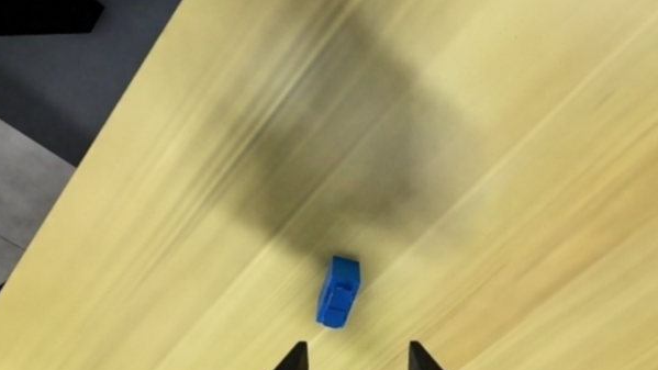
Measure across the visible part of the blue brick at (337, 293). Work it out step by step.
Real size ≈ 3.7 cm
Edge pixels: (326, 327), (350, 259)
Apparent size = √((350 − 326)² + (327 − 259)²) = 72 px
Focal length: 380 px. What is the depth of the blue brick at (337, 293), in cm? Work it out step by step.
Depth = focal length × real size / apparent size = 380 × 3.7 / 72 = 19.5 cm
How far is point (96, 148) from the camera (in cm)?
18.4
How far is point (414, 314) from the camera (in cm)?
23.0
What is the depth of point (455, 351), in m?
0.243
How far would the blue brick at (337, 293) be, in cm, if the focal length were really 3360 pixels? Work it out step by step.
Depth = focal length × real size / apparent size = 3360 × 3.7 / 72 = 172.7 cm
